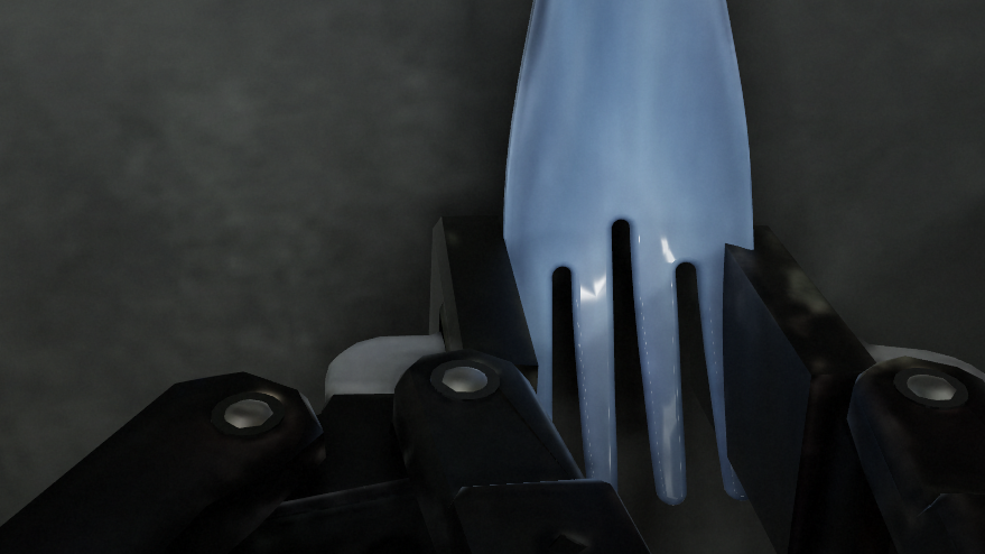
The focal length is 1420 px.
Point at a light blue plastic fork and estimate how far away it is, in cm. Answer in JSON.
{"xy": [623, 5], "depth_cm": 15.2}
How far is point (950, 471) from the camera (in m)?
0.11
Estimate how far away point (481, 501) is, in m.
0.10
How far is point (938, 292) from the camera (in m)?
0.18
